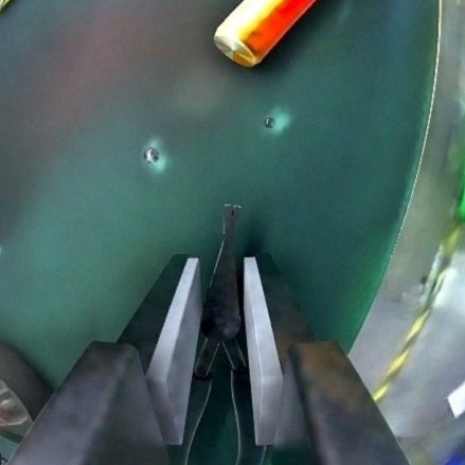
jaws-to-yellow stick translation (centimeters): 1.5 to the right; 8.3 up; 0.5 forward
